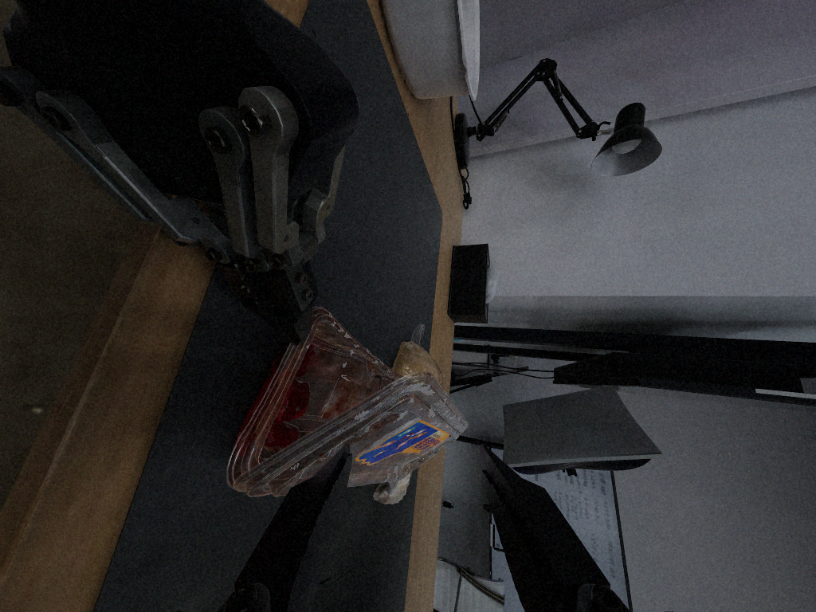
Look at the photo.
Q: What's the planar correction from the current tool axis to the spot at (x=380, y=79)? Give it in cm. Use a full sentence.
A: The in-plane displacement from the gripper axis to the spot at (x=380, y=79) amounts to 3.5 cm left and 31.7 cm up.
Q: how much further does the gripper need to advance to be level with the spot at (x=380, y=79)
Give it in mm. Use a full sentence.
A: The gripper's remaining advance to be level with the spot at (x=380, y=79) is 185 mm.
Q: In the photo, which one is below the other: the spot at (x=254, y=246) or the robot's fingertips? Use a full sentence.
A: The robot's fingertips appear below the spot at (x=254, y=246) in the photo.
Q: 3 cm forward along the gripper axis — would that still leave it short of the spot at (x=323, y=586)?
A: yes
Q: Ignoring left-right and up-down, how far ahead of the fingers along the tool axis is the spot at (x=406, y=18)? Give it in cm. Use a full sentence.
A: Counting only the direction the gripper points, the spot at (x=406, y=18) is ahead of the jaw tips by 18.6 cm.
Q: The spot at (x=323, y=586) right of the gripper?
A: no
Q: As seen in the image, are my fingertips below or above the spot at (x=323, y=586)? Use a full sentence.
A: In the image, the fingertips are above the spot at (x=323, y=586).
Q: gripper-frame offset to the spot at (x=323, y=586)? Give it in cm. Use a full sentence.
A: Measured from the fingertips in the gripper's frame, the spot at (x=323, y=586) lies 7.4 cm left, 17.6 cm down and 7.6 cm forward.
